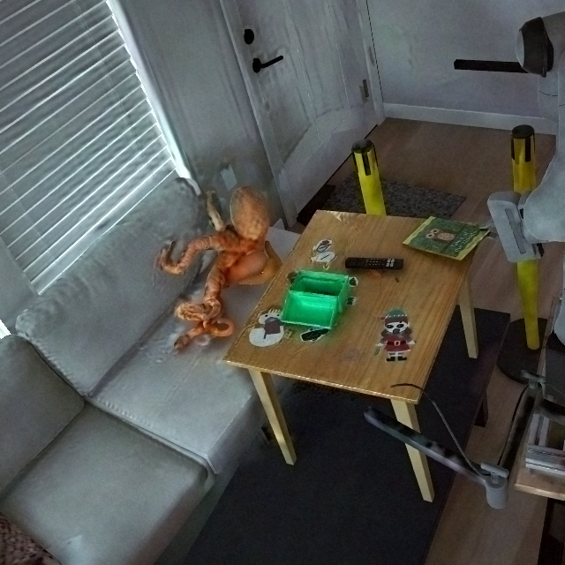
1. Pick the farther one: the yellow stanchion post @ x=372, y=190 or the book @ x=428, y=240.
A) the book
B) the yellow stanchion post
B
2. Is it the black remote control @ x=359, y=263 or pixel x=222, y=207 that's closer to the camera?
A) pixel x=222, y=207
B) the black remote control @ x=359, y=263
B
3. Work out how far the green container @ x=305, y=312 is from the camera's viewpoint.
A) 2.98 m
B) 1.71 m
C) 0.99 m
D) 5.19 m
B
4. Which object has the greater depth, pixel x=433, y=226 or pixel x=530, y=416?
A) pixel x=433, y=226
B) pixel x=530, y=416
A
